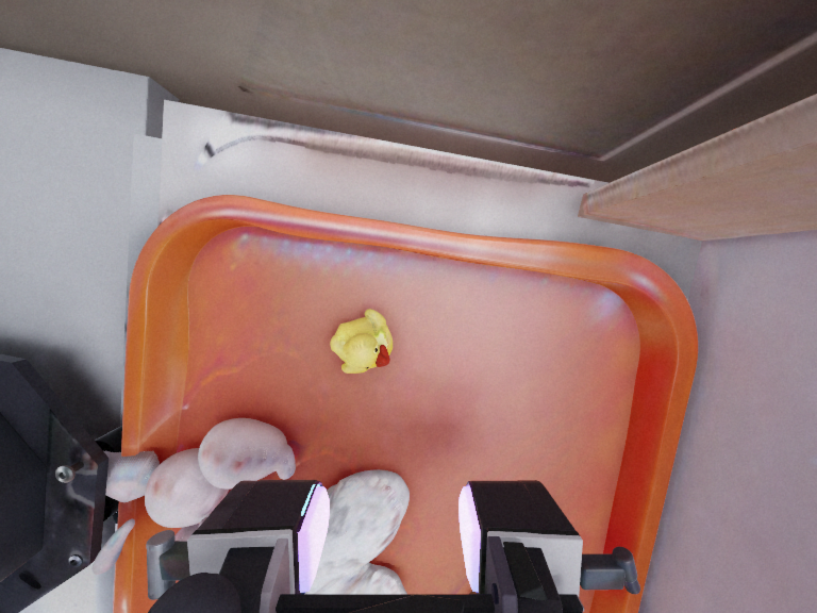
[INFO] TCP aim correction toward the yellow duck: Left: 0.017 metres, then up: 0.054 metres
[INFO] the spot at pixel (549, 302) or the spot at pixel (662, 303) closer to end-of-arm tool: The spot at pixel (549, 302)
[INFO] fingertip-to-spot at pixel (313, 164) distance: 0.166 metres
[INFO] gripper advance to level with the yellow duck: 0.031 metres
